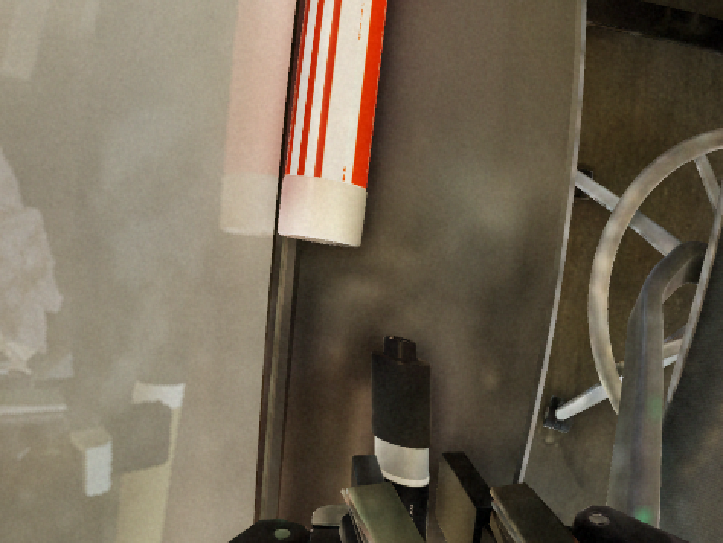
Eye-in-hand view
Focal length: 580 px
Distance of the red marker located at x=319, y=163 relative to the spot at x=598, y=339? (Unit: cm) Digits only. 67.8
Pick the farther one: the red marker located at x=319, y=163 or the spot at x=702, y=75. spot at x=702, y=75
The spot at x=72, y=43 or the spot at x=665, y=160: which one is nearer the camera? spot at x=72, y=43
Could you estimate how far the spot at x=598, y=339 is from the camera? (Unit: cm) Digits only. 73.8
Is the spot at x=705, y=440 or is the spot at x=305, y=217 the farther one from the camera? spot at x=705, y=440
